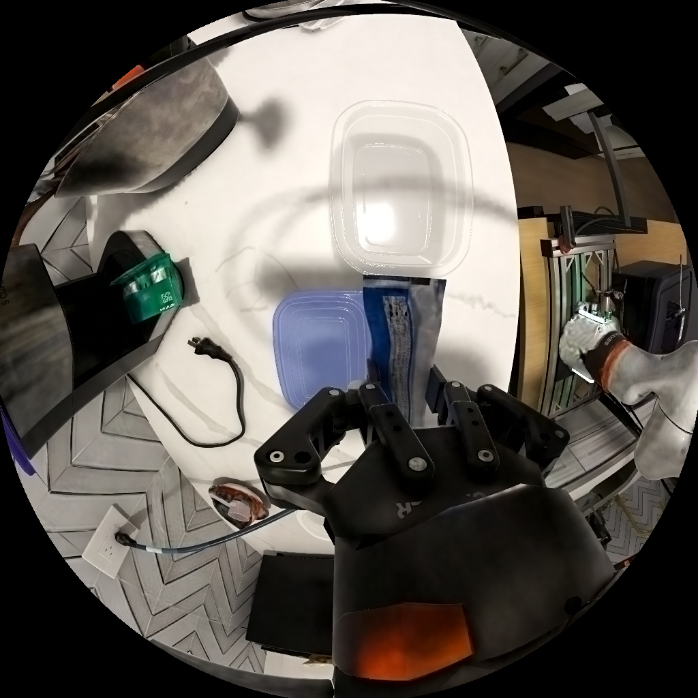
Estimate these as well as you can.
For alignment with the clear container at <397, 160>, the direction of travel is right.
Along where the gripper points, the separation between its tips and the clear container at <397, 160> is 100 mm.
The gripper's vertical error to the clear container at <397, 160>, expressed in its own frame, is 184 mm up.
